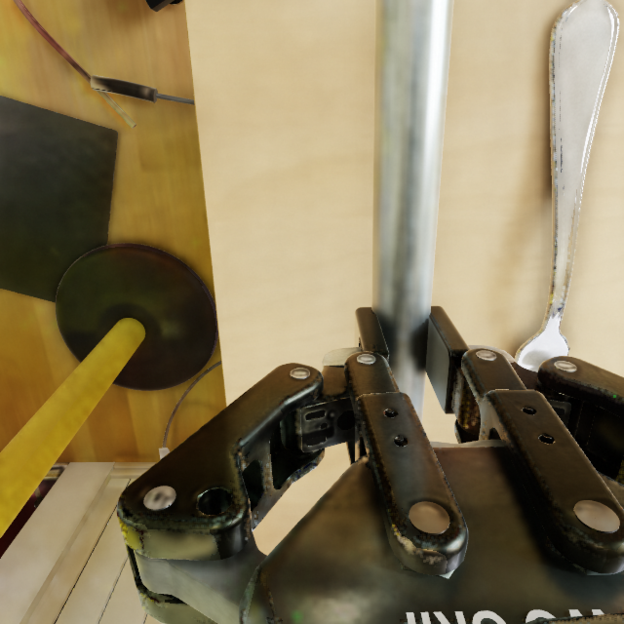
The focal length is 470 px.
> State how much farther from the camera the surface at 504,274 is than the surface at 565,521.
~14.8 centimetres
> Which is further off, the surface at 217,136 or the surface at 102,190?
the surface at 102,190
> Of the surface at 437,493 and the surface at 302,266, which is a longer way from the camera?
the surface at 302,266
